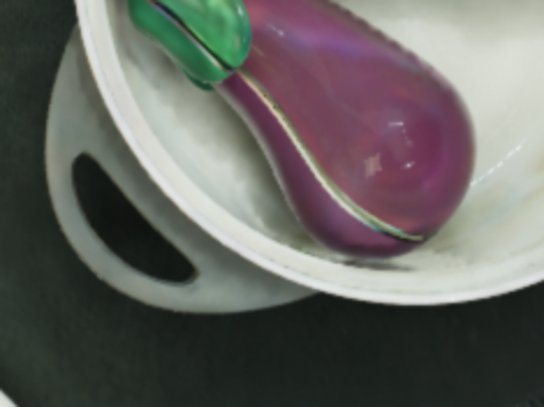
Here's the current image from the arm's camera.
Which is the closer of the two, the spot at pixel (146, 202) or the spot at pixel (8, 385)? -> the spot at pixel (146, 202)
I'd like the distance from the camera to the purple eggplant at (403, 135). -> roughly 24.4 cm
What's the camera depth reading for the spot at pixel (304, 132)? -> roughly 25.1 cm
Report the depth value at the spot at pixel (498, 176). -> roughly 28.4 cm
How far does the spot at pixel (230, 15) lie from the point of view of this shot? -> roughly 25.1 cm
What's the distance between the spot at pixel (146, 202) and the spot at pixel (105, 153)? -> roughly 1.1 cm
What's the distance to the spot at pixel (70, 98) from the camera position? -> roughly 23.0 cm
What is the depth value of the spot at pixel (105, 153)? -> roughly 23.1 cm
